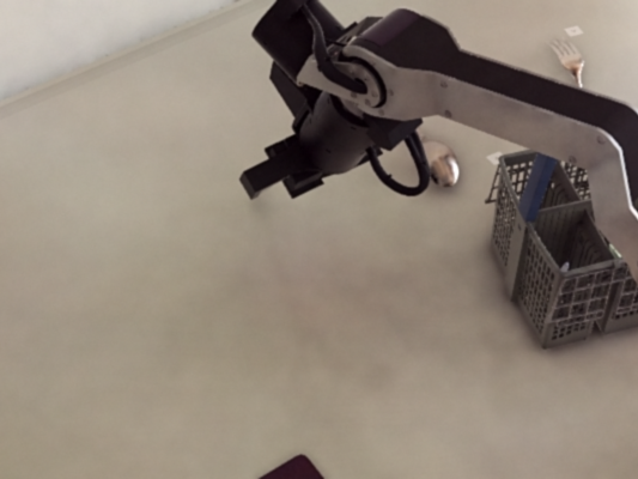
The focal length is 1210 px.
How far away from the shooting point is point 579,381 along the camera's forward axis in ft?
3.669

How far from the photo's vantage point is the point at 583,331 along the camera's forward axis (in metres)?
1.134

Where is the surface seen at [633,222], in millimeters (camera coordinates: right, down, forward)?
(192, -11, 739)

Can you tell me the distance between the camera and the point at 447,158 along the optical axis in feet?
4.156

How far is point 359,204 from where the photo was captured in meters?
1.258

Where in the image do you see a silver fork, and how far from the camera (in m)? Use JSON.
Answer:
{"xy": [572, 66], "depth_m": 1.359}

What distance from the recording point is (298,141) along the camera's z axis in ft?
3.307

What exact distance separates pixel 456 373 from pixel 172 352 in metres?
0.266

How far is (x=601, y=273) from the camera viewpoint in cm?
106.6

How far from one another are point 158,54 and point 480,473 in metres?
0.635

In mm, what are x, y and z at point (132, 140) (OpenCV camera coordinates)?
(-203, -107, 1317)

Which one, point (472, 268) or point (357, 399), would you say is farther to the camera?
point (472, 268)

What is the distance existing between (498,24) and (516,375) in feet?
1.627

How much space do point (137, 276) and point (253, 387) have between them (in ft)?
0.579

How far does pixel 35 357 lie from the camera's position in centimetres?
113.6

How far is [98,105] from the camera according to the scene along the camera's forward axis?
4.433ft

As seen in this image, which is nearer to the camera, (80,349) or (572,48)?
(80,349)
